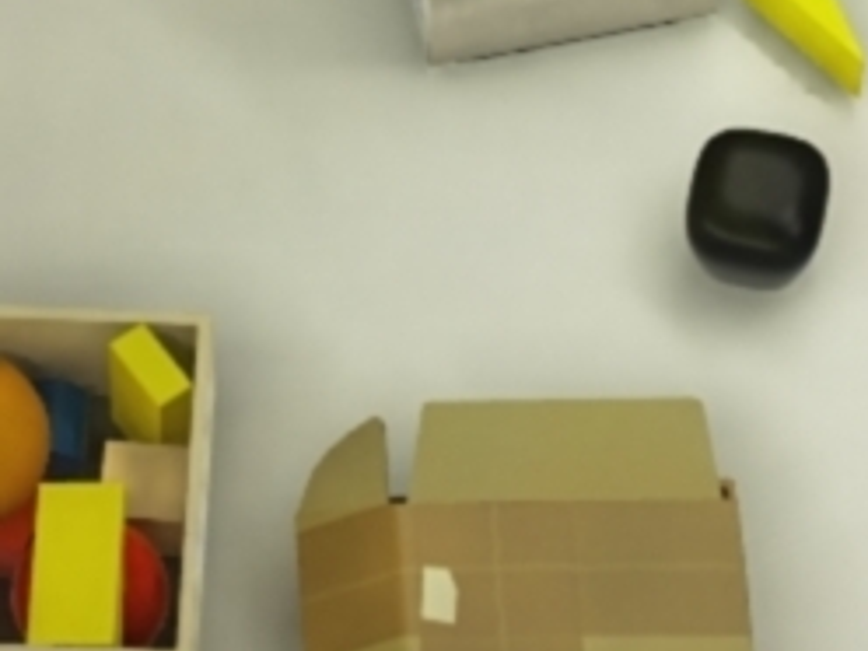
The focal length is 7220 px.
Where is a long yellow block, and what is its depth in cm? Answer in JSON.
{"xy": [75, 561], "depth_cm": 244.4}
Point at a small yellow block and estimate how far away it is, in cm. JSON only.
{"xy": [148, 404], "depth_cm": 248.4}
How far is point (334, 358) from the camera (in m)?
2.56
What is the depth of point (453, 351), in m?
2.56
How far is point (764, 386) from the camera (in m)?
2.56
